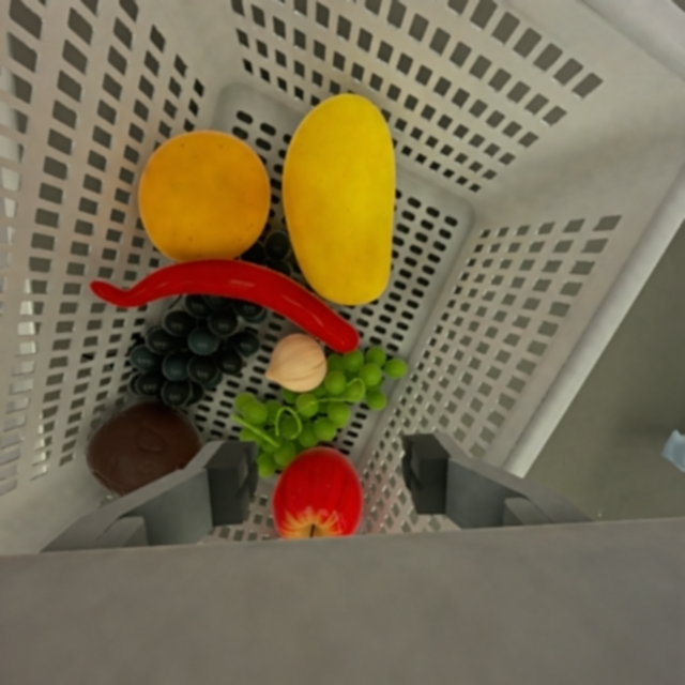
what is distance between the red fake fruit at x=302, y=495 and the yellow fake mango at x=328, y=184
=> 186 mm.
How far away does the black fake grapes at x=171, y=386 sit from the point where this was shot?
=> 173 mm.
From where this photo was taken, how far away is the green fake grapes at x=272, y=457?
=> 201 mm.
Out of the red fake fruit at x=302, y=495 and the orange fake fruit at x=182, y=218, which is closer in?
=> The orange fake fruit.
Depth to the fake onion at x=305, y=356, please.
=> 168 mm.
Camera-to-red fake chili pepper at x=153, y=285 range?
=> 128 mm.
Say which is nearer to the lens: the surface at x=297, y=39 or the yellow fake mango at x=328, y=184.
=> The yellow fake mango at x=328, y=184.
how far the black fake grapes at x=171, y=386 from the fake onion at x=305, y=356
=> 94 mm.
